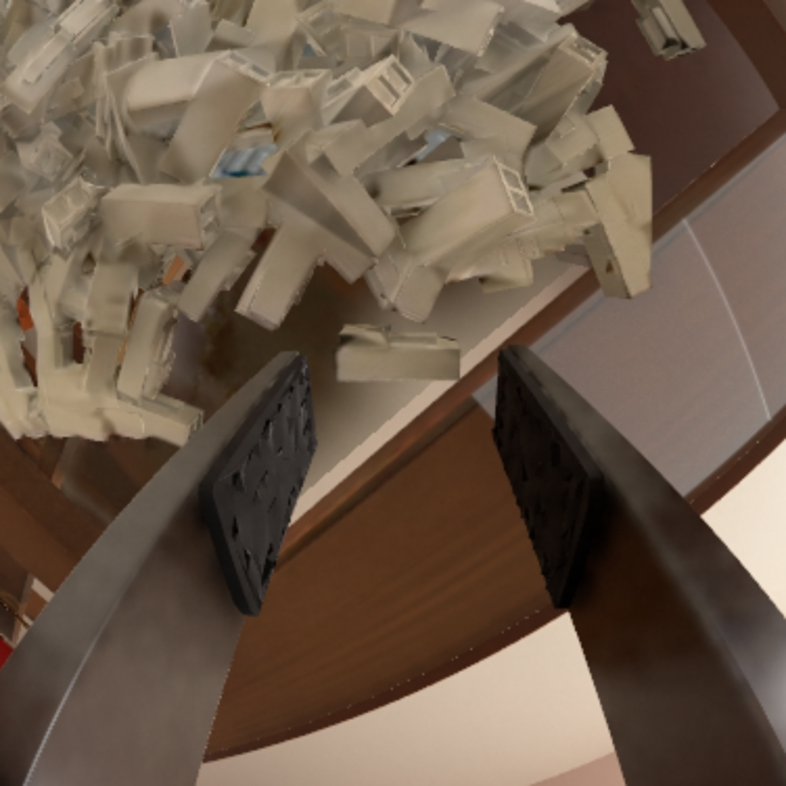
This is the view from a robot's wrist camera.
Prompt: In the wrist-mounted camera's frame, is an up or a down shift needed to point at the spot at (241, 166)?
Response: Up.

Prompt: gripper to the spot at (228, 172): go left or go right?
Response: Left.

Prompt: gripper has to go left to reach the spot at (241, 166)?
Response: Yes.

Prompt: how far in front of the tool tip is the spot at (241, 166), along the approach
A rough figure will do.
Response: 1cm.

Prompt: Does pointing the jaws straight at the spot at (228, 172) require an upward or a downward shift in the gripper camera image?
Response: Up.

